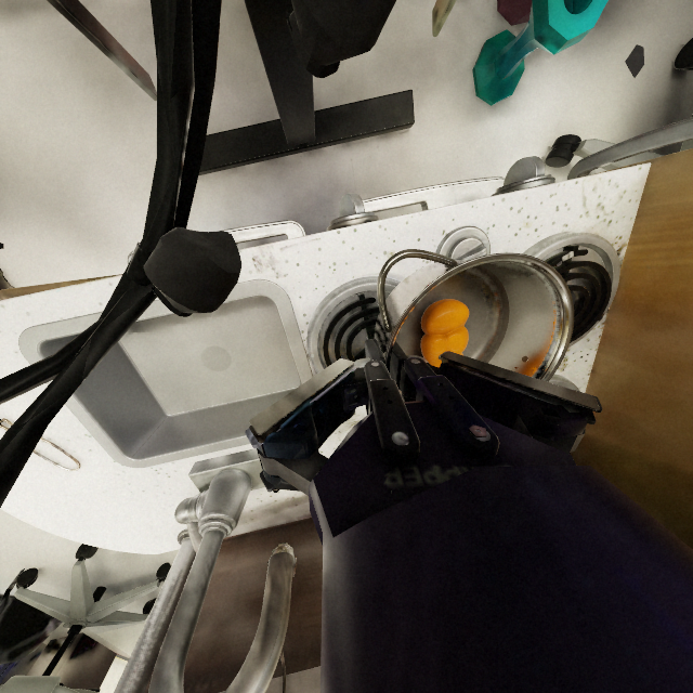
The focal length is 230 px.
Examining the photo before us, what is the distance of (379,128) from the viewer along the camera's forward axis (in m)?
0.597

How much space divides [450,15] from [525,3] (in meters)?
0.160

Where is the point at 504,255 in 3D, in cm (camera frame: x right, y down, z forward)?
(8.7, -5.0, 12.7)

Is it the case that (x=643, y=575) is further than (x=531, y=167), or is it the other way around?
(x=531, y=167)

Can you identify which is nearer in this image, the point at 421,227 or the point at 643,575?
the point at 643,575

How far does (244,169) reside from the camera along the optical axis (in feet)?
2.062

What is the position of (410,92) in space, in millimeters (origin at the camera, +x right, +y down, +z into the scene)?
(161, -636, 575)

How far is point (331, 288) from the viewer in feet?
0.731

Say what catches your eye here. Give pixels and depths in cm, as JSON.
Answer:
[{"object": "teal dumbbell-shaped stand", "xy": [506, 49], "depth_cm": 54.7}, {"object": "grey curved bar", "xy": [636, 146], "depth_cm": 24.6}, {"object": "desk chair", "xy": [87, 602], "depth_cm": 110.2}]

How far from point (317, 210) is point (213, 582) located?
0.818 metres

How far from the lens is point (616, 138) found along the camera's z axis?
0.694 meters

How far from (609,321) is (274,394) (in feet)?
1.408

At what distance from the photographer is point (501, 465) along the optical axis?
0.226 ft

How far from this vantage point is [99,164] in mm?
592

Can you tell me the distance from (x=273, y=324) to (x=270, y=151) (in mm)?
567

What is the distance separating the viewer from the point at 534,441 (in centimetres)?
7.8

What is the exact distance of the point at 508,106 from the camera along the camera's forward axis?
2.087 ft
